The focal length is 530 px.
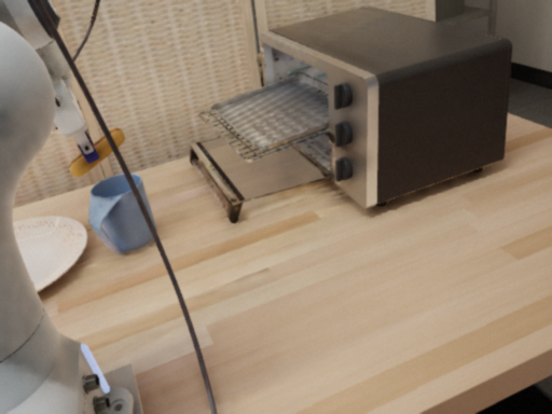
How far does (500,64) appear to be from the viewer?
0.77 metres

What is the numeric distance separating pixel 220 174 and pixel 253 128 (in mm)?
98

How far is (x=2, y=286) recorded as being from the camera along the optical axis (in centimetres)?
40.4

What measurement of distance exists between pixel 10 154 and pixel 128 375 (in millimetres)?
324

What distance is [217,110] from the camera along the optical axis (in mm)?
1026

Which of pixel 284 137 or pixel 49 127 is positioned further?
pixel 284 137

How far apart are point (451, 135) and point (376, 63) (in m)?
0.16

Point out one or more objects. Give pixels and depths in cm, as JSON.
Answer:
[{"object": "black toaster oven", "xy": [411, 118], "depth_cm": 75.3}]

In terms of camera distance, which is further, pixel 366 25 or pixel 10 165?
pixel 366 25

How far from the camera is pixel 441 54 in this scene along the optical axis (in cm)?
74.9

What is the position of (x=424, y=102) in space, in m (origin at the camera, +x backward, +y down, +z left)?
(-0.750, -0.148, -0.211)

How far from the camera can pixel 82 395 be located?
47.1 centimetres

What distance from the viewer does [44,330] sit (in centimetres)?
45.3

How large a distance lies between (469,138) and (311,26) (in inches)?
15.25

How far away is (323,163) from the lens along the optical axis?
90.6 centimetres

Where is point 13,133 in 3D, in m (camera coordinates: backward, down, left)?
(-0.339, -0.047, 0.169)

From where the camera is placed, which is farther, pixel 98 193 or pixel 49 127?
pixel 98 193

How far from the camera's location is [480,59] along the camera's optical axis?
75.5cm
